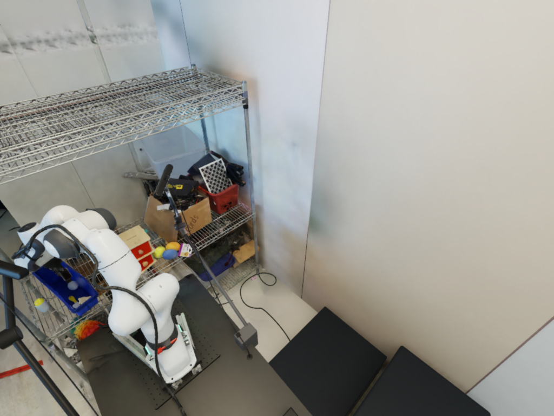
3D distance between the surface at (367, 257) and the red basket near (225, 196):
102 cm
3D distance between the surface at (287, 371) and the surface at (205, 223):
107 cm
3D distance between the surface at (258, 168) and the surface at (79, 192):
148 cm
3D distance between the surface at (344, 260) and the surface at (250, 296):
99 cm
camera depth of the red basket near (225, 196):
200 cm
